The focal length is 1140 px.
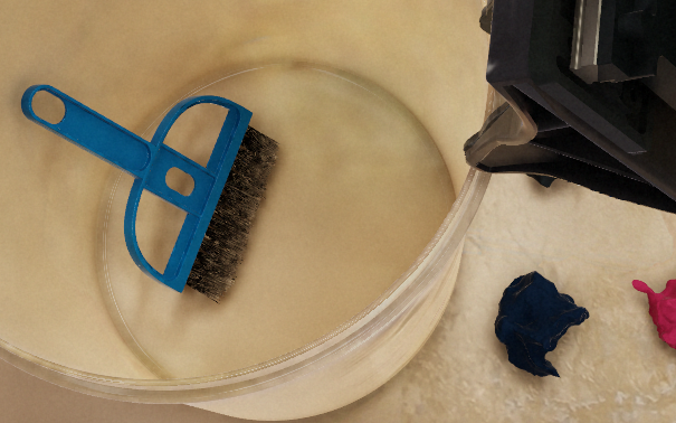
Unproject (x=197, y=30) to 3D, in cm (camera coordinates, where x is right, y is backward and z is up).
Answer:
(-7.6, -61.6, 9.8)

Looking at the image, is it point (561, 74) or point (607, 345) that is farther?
point (607, 345)

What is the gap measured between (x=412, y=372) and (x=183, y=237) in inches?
5.62

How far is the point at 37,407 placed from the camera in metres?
0.633

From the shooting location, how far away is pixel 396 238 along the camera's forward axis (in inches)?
24.89

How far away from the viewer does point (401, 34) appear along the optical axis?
22.02 inches

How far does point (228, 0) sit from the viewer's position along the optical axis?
59.4cm

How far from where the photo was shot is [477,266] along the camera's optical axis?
62.9 cm

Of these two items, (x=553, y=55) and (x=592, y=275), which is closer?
(x=553, y=55)

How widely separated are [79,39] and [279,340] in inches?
7.60

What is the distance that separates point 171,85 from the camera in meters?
0.655

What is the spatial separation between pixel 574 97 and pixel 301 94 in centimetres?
41.9

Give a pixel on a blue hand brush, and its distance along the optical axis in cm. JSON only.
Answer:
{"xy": [115, 139], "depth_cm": 56.7}

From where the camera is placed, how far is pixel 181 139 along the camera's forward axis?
0.661m

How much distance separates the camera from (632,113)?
0.271 m

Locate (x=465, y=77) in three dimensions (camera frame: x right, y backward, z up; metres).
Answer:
(0.054, -0.486, 0.057)

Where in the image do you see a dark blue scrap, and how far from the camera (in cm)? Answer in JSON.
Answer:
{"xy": [552, 312], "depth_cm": 59.2}

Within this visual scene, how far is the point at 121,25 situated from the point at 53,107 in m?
0.054

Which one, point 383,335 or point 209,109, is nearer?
point 383,335
